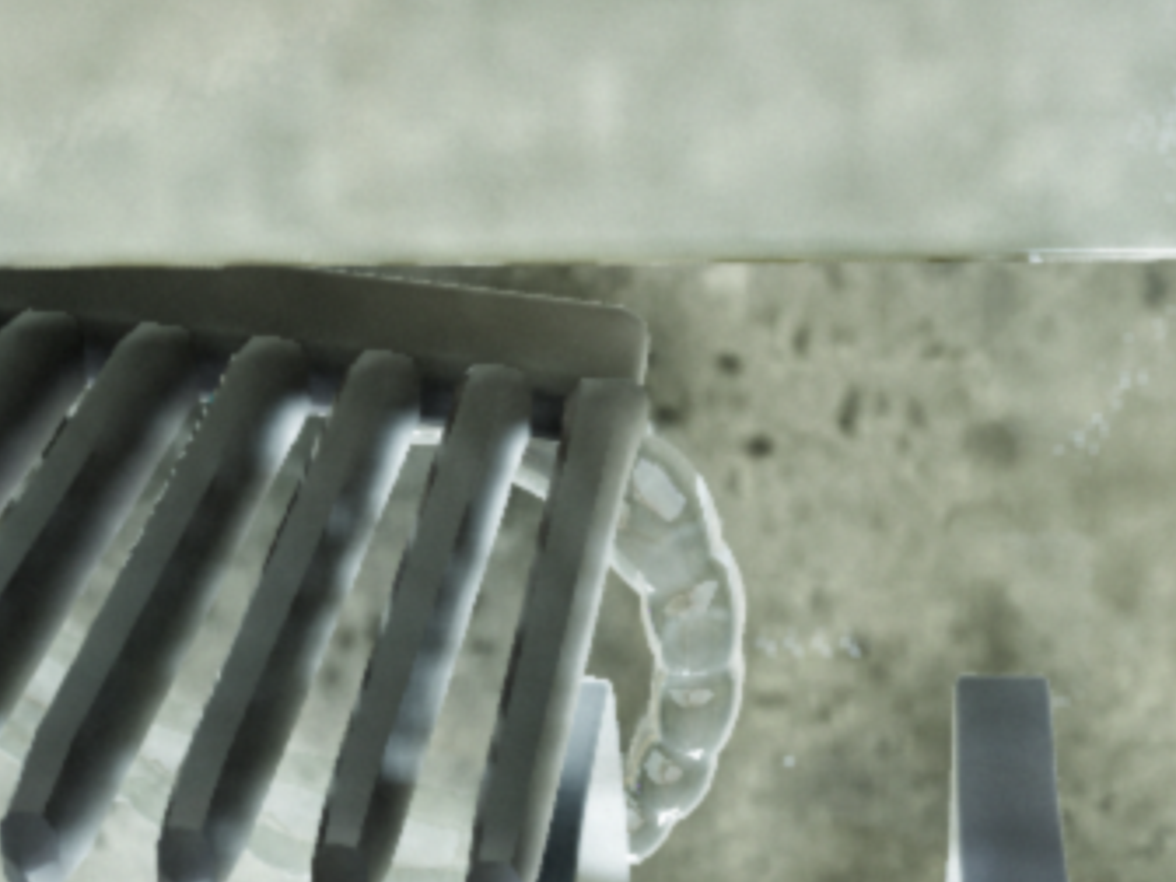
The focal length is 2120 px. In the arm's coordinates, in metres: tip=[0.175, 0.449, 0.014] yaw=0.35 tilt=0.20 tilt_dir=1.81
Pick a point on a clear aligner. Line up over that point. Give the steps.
Clear aligner: at (691, 554)
Where the gripper would land: (781, 731)
Error right in the picture ≈ -0.006 m
Error up in the picture ≈ 0.019 m
Picture right, in the arm's axes = (cos(yaw), sin(yaw)) = (cos(0.35), sin(0.35)) = (0.939, 0.343)
Picture up, in the arm's axes = (-sin(yaw), cos(yaw)) = (-0.343, 0.939)
Move = error right × picture right + error up × picture up = -0.006 × (0.939, 0.343) + 0.019 × (-0.343, 0.939) = (-0.012, 0.016) m
New position = tip + move = (0.175, 0.449) + (-0.012, 0.016) = (0.163, 0.465) m
Length of the move = √((-0.012)² + 0.016²) = 0.02000 m
Lined up already (within 0.02 m)? 0.02000 ≥ 0.02, so no
